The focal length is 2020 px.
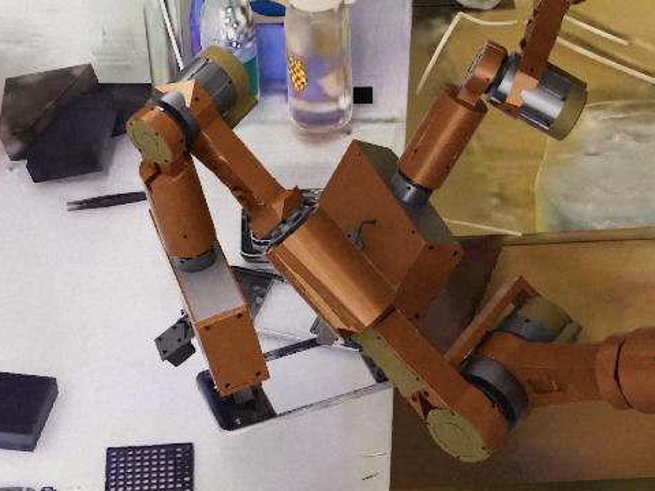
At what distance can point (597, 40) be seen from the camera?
2352 millimetres

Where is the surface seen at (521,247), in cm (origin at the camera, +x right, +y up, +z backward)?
(20.0, -0.2, -208.5)

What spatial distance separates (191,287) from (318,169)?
1.781 ft

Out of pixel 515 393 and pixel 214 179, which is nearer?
pixel 515 393

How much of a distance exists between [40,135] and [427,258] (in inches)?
24.03

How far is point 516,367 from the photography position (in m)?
1.592

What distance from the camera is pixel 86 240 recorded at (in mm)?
2054

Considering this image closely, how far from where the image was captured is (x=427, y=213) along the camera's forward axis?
1728 mm

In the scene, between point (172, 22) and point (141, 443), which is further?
point (172, 22)

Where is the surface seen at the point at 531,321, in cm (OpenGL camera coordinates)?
(16.4, -6.1, -163.2)

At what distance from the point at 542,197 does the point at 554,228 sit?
0.126 ft

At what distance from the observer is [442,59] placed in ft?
8.086

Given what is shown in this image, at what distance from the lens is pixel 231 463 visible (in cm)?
180.8

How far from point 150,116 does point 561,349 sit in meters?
0.367

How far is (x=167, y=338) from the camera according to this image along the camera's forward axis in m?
1.684

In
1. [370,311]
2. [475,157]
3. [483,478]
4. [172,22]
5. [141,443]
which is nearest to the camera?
[370,311]

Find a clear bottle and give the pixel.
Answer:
(330, 109)

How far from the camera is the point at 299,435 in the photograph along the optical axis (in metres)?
1.832
